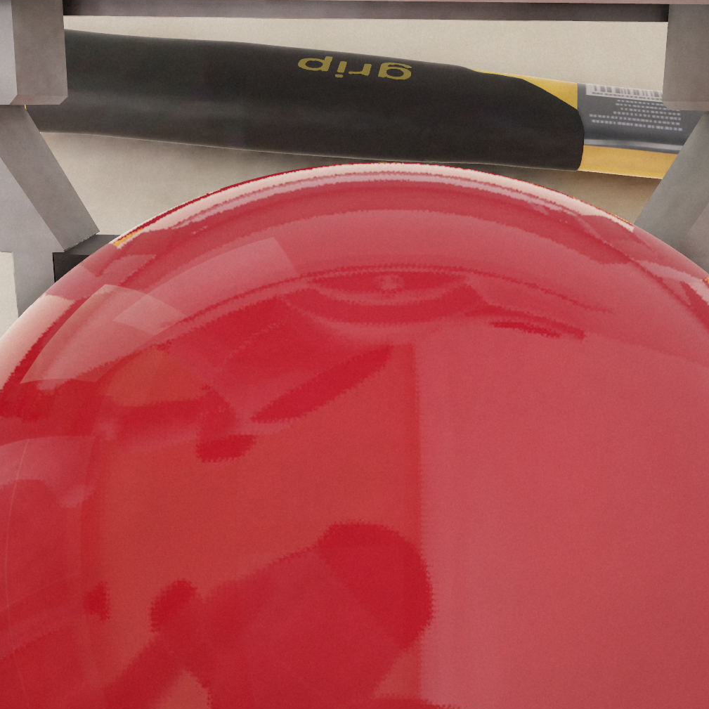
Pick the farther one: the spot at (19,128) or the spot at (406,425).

The spot at (19,128)

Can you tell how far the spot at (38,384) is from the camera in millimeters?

70 millimetres

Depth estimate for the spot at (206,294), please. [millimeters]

69 millimetres

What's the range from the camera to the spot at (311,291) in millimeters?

67 millimetres

